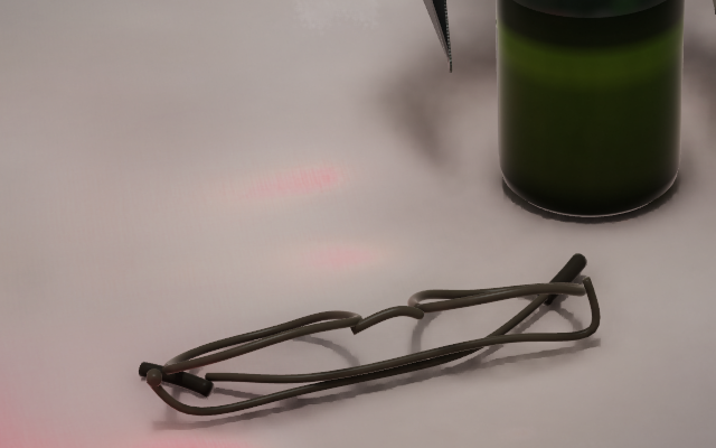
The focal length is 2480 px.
1. i need the depth for the spot at pixel [547, 339]
Options: 392 mm | 1358 mm | 730 mm
730 mm
2. camera to the eyeglasses at pixel [453, 352] distance pls
Options: 2181 mm | 1256 mm | 3787 mm | 724 mm
724 mm
3. Distance of the spot at pixel [531, 168] from the lens?
Options: 288 mm | 1313 mm | 477 mm | 791 mm
791 mm
4. What depth would a depth sensor at the camera report for the spot at pixel [621, 211]?
Options: 1451 mm | 793 mm
793 mm
5. Give me the depth of the spot at pixel [650, 8].
Options: 511 mm | 759 mm
759 mm
6. Quick one: depth of the spot at pixel [288, 381]?
Options: 329 mm | 715 mm | 1553 mm
715 mm
